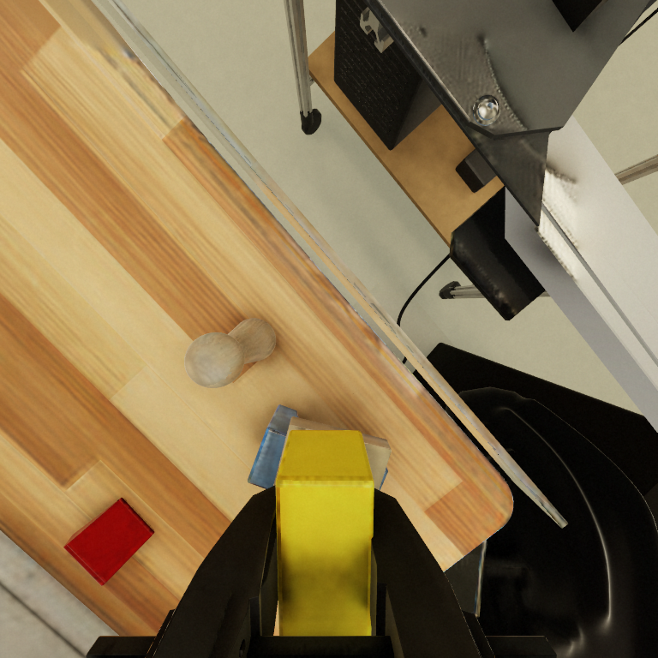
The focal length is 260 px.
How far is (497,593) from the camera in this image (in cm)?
22.0

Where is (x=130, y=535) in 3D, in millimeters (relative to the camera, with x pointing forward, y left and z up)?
(148, 114, -119)

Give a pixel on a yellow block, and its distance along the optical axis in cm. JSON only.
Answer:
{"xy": [336, 555], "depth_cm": 7.4}

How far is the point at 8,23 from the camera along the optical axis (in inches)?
4.97

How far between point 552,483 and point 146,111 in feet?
1.328

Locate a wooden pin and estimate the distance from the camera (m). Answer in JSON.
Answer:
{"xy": [212, 368], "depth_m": 0.084}

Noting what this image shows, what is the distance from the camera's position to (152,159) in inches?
5.25

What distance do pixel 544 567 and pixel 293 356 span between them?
269 mm

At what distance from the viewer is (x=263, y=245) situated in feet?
0.453

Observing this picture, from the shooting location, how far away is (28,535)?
15.6cm

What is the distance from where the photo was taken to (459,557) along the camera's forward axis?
15.8cm

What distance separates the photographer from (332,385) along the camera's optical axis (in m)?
0.146

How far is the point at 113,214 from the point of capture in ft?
0.446

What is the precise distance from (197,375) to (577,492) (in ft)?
0.982

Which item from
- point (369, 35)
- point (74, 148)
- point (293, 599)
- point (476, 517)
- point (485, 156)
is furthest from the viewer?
point (369, 35)

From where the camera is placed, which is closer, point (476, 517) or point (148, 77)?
point (148, 77)

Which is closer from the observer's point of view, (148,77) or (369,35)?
(148,77)

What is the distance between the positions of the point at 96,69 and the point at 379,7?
0.455ft

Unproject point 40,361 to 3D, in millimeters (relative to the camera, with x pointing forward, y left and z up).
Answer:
(144, 161, -18)
